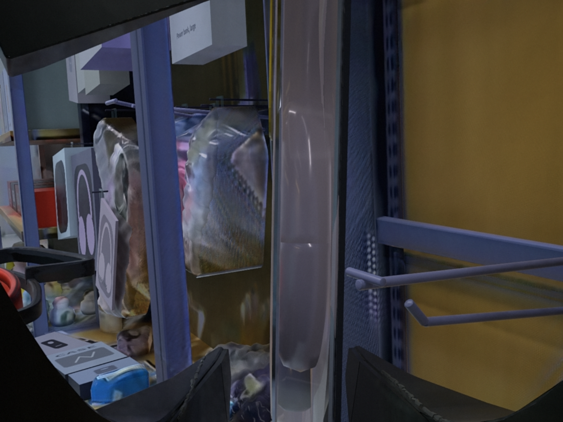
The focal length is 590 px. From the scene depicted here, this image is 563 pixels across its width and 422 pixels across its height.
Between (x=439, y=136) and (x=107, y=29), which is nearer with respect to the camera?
(x=107, y=29)

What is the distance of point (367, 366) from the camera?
0.375 feet

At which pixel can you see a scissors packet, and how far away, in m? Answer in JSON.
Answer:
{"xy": [306, 143], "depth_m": 0.099}

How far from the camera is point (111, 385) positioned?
1.064 metres

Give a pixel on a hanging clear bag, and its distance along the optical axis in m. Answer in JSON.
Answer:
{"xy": [229, 230], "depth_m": 0.723}

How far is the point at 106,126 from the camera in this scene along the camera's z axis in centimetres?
87.8

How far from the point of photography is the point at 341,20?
9.3cm

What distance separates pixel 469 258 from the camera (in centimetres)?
57.0

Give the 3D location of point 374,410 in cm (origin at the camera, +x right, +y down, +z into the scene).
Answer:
(1.7, 3.6, 10.6)

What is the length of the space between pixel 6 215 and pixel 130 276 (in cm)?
124.6

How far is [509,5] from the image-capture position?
54.3cm

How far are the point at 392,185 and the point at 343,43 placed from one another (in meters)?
0.622

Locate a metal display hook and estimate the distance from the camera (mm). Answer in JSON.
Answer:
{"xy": [372, 282], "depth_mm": 321}

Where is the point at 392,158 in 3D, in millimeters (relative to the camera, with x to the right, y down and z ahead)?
(131, -62, 697)

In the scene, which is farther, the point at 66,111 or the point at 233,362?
the point at 66,111

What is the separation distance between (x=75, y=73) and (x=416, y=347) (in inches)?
37.87

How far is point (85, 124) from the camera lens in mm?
1482

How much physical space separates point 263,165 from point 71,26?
0.587 m

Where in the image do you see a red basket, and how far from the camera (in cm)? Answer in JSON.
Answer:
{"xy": [77, 264], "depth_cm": 61.1}

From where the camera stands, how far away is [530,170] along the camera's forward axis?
541 mm

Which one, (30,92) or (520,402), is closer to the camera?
(520,402)
